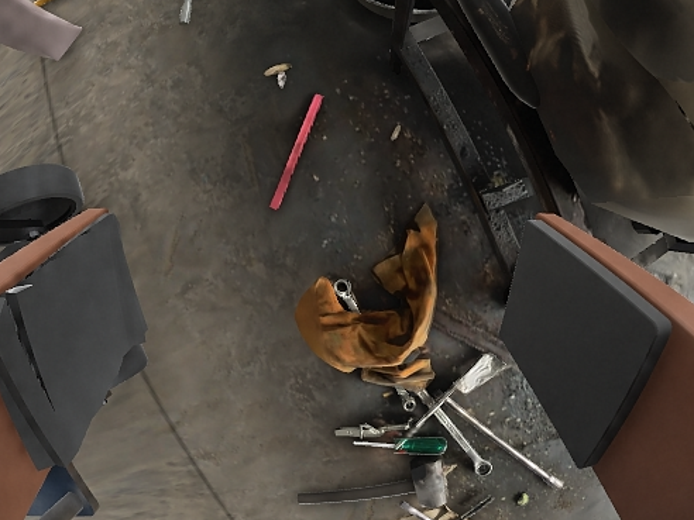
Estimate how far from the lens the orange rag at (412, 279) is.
Approx. 49.4 cm.

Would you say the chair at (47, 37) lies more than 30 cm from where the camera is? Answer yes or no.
Yes.

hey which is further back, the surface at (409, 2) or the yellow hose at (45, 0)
The yellow hose at (45, 0).

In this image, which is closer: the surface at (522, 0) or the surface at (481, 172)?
The surface at (522, 0).

